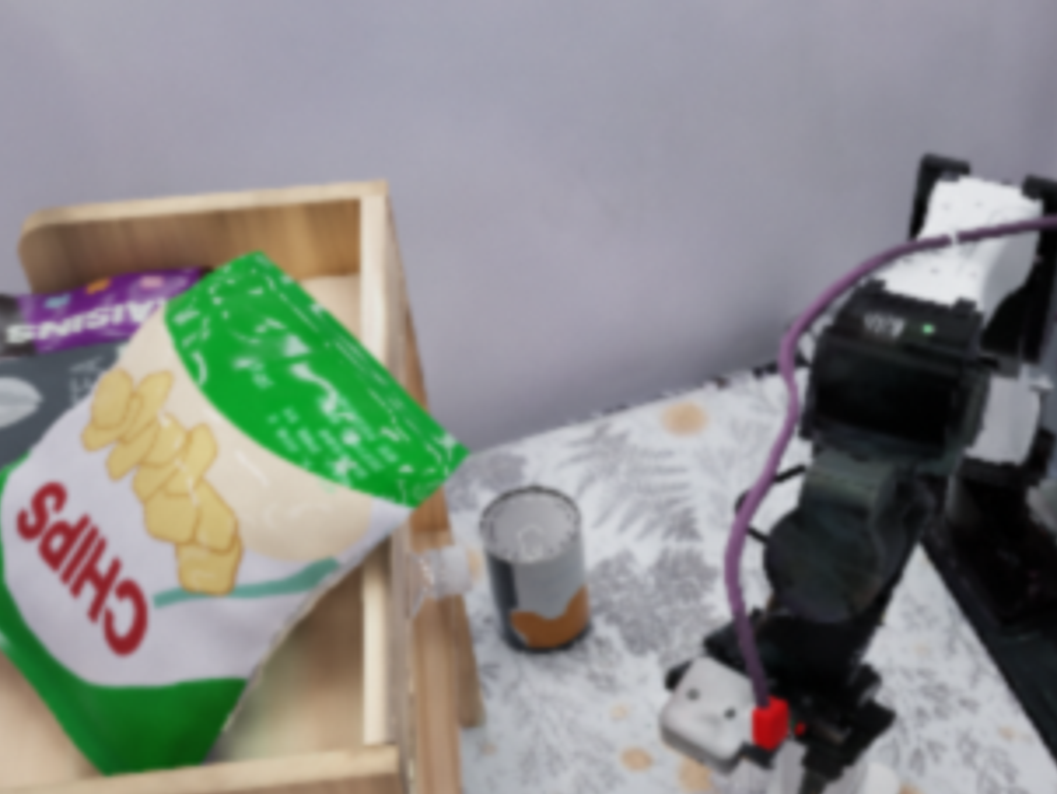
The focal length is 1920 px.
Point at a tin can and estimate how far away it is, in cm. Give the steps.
Position in the image: (526, 613)
Endpoints: (526, 486), (545, 657)
Apparent size = sqrt((545 - 526)**2 + (657 - 486)**2) = 172 px
Actual size ~ 13.2 cm
Depth = focal length * actual size / apparent size = 1920 * 13.2 / 172 = 147.3 cm
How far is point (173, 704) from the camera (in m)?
0.826
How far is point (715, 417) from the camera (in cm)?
161.9
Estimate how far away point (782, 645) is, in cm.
96.2
